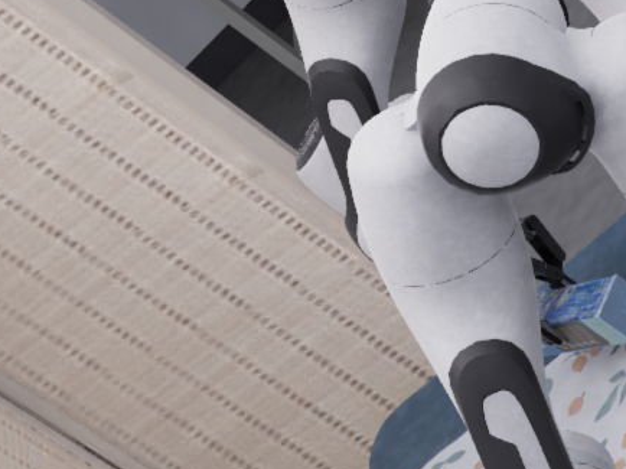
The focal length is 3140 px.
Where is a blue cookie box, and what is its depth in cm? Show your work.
Pixel: (592, 306)
Edge pixels: (590, 281), (601, 347)
Size in pixels = √((601 − 590)² + (347 − 281)²) = 67 px
Physical size ≈ 6.9 cm
Depth = focal length × physical size ÷ size in pixels = 3140 × 6.9 ÷ 67 = 323.4 cm
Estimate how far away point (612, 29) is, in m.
2.209
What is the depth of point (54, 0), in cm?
329.4
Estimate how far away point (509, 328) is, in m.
2.293
